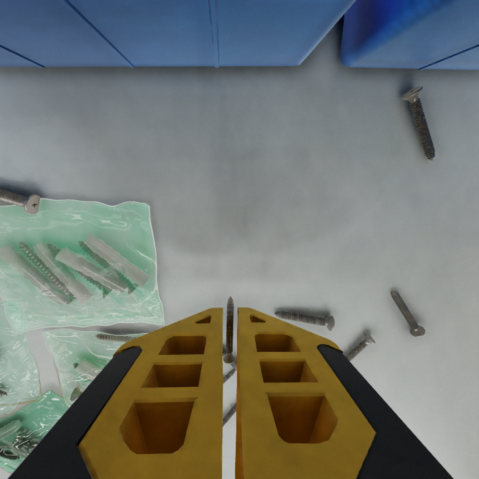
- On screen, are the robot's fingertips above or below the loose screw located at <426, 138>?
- Below
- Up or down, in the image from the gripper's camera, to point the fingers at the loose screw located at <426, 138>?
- Up
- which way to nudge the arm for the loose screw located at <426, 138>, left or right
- Right
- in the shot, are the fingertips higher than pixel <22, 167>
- No
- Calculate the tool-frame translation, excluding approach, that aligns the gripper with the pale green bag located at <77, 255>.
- Left by 0.058 meters and up by 0.019 meters
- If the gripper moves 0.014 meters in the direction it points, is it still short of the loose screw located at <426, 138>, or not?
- Yes
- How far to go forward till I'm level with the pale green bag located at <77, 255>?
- 0.014 meters
